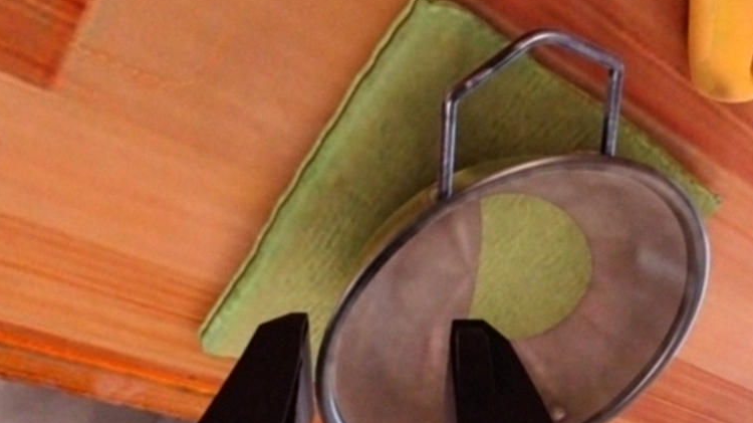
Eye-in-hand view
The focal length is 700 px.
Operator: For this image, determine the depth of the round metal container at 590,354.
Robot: 19.5 centimetres
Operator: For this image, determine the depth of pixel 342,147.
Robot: 15.5 centimetres
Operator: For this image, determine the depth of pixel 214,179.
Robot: 15.9 centimetres
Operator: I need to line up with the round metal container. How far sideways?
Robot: 5.9 centimetres right
